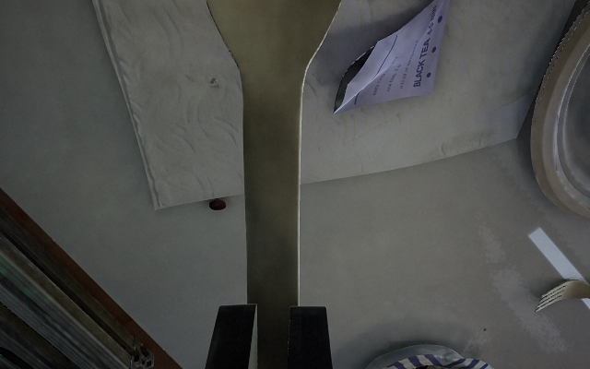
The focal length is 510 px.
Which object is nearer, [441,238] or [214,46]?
[214,46]

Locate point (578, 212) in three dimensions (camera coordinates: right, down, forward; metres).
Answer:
(0.205, 0.020, 0.365)

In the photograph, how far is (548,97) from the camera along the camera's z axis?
0.995 feet

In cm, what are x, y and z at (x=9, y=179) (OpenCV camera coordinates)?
(-17.8, -0.3, 31.5)

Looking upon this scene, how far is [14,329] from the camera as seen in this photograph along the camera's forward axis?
1.525ft

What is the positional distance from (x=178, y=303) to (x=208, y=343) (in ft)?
0.186

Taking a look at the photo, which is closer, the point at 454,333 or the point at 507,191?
the point at 507,191

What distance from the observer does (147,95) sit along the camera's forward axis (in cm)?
29.1

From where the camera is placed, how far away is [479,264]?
41.9 cm

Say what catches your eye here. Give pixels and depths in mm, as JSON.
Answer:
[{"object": "cream plastic fork", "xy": [582, 287], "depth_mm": 447}, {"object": "paper plate", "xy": [542, 85], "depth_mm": 302}, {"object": "small lavender wrapper", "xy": [405, 69], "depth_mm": 290}]

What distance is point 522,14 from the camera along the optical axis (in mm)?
293

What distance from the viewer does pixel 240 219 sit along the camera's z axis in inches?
14.08

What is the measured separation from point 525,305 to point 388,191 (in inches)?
8.00

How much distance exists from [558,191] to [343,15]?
197 mm

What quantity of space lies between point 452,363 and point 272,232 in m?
0.389

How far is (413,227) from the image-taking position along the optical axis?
384 mm

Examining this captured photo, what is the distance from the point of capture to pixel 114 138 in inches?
12.13

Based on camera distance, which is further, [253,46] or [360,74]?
[360,74]
